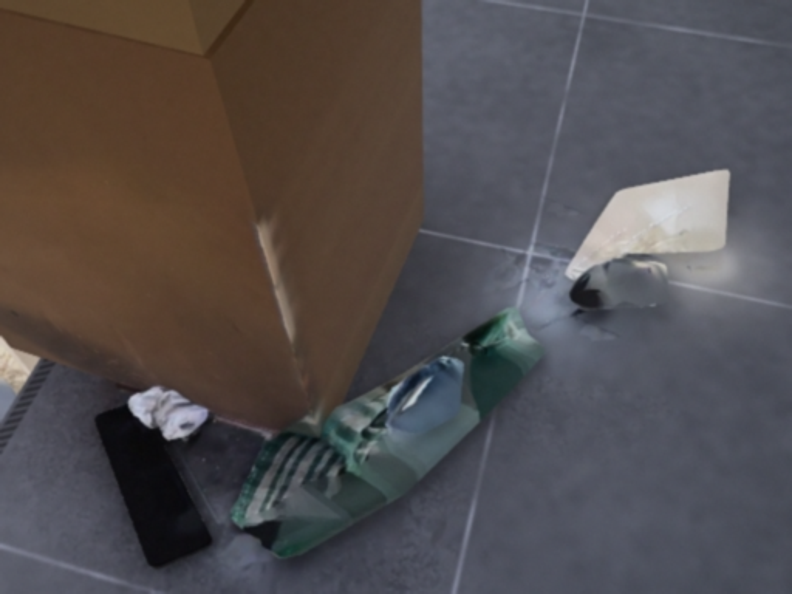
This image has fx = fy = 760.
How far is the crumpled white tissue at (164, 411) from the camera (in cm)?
62.6
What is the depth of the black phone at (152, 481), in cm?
57.3
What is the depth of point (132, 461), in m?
0.62
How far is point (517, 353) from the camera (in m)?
0.66
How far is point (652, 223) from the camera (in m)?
0.73
